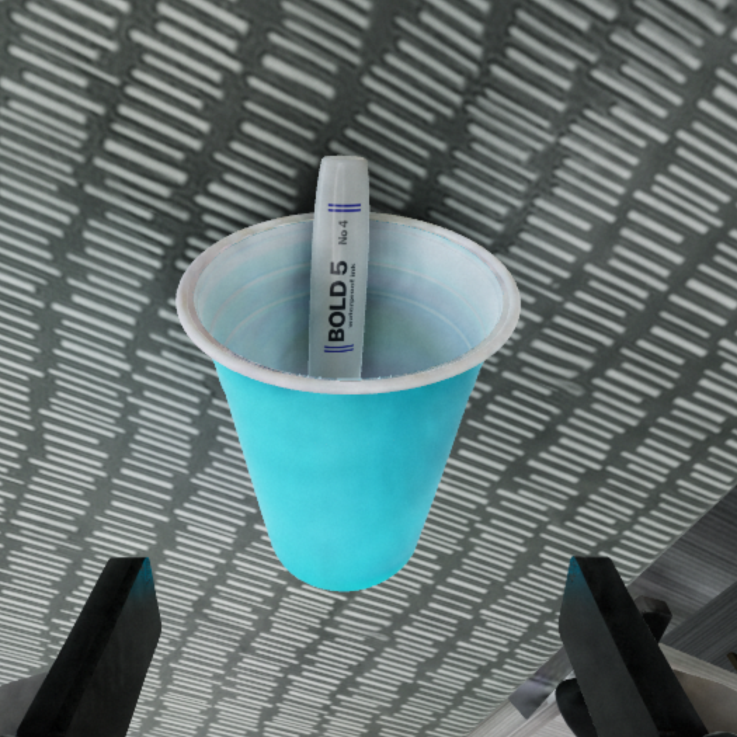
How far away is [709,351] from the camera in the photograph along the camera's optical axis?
24.1cm

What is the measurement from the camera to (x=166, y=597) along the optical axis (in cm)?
30.7

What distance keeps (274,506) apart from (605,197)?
15.6 centimetres

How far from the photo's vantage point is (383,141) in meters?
0.20

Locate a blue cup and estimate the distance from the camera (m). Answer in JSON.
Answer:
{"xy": [323, 470], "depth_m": 0.165}

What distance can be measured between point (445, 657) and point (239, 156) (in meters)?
0.29

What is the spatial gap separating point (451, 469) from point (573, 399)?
0.203 feet

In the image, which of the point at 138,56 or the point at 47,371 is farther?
the point at 47,371

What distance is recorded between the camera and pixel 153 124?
19.1cm

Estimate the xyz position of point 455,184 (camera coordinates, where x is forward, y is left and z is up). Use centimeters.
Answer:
(20.4, -3.0, 6.4)

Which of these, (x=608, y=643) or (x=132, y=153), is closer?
(x=608, y=643)

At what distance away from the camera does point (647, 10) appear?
18.0cm

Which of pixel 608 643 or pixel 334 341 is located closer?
pixel 608 643

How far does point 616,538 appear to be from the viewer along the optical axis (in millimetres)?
294

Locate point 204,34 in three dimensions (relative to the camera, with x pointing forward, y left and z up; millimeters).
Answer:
(180, 51, 103)

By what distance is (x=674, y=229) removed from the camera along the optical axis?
0.703ft

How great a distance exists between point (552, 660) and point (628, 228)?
1.32 m

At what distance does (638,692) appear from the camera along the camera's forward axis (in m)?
0.09
